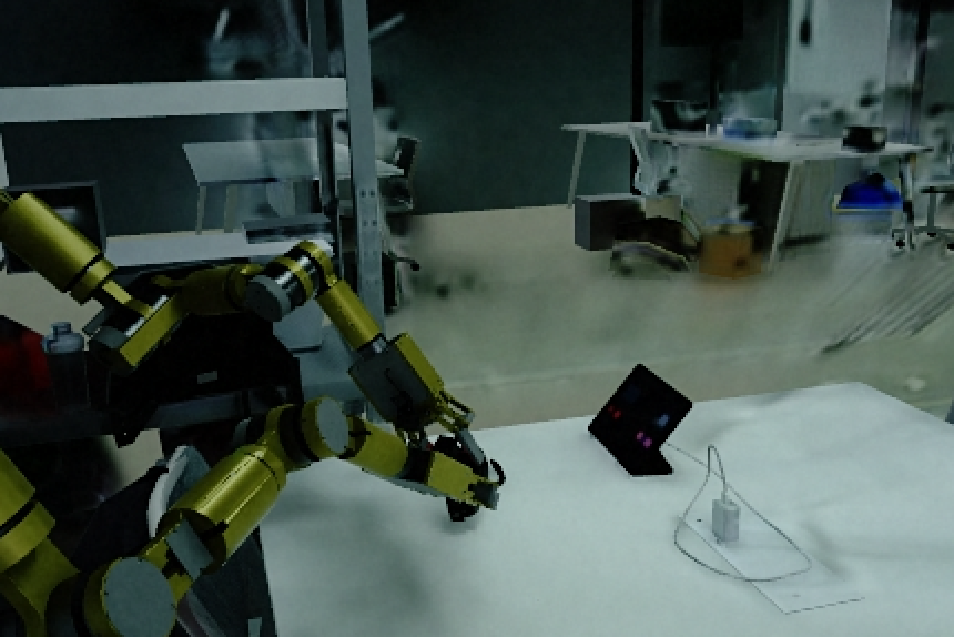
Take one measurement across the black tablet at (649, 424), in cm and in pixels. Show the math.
Physical size ≈ 14.9 cm
Edges: (619, 463), (677, 390)
Size in pixels = √((677 - 619)² + (463 - 390)²) = 93 px
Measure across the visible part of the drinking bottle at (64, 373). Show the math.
Physical size ≈ 18.8 cm
Edges: (60, 322), (68, 412)
Size in pixels = √((68 - 60)² + (412 - 322)²) = 90 px
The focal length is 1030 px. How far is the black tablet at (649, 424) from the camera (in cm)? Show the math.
Depth = focal length · physical size / size in pixels = 1030 · 14.9 / 93 = 165.0 cm
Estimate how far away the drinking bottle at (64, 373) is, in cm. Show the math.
Depth = focal length · physical size / size in pixels = 1030 · 18.8 / 90 = 215.2 cm
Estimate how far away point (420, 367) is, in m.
1.39
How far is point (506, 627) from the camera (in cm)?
120.6
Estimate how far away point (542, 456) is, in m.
1.72
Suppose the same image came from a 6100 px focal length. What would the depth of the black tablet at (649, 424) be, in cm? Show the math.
Depth = focal length · physical size / size in pixels = 6100 · 14.9 / 93 = 977.3 cm
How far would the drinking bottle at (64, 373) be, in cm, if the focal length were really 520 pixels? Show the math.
Depth = focal length · physical size / size in pixels = 520 · 18.8 / 90 = 108.6 cm
